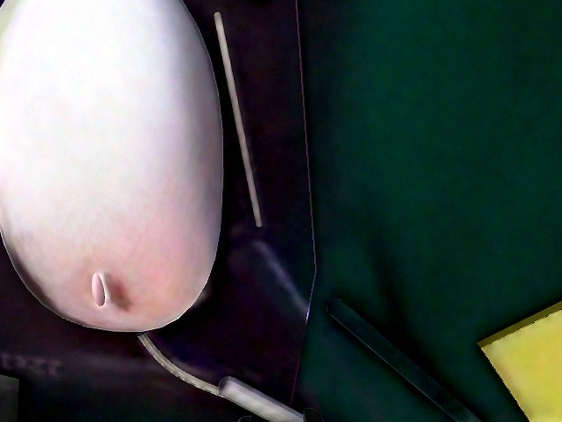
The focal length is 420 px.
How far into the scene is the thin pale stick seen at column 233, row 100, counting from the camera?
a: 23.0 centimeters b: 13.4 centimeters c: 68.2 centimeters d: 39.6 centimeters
b
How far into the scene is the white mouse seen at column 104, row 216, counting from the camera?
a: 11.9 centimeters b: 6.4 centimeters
a
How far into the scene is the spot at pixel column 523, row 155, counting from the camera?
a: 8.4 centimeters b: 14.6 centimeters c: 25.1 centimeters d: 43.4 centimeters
b
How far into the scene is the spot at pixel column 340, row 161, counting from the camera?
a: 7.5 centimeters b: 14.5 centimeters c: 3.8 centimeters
b
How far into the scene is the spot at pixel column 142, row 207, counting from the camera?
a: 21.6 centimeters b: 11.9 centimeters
b
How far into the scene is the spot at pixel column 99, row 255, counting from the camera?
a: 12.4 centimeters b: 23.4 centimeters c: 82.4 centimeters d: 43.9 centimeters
a
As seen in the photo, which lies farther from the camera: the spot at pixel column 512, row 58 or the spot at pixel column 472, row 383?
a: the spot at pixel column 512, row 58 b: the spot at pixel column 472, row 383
b
